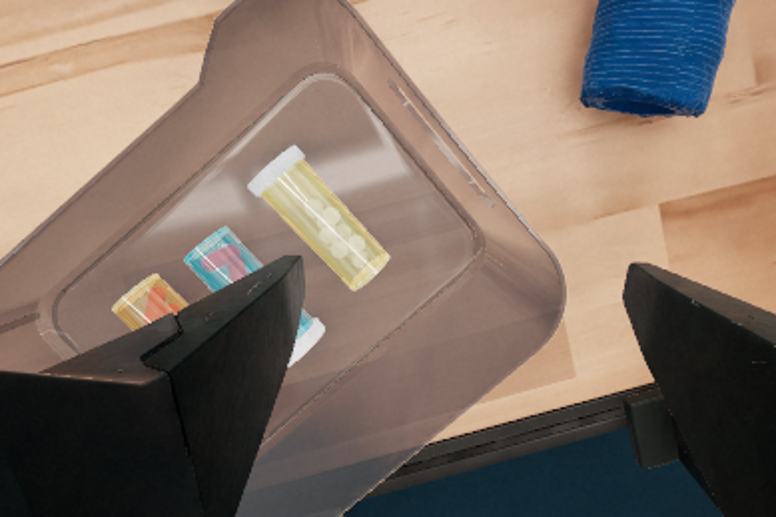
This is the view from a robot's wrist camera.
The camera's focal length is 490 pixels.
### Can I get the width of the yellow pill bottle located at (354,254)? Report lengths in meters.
About 0.021 m.

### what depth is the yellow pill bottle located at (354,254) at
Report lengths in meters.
About 0.205 m.

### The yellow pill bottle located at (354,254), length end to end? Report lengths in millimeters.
About 56 mm.

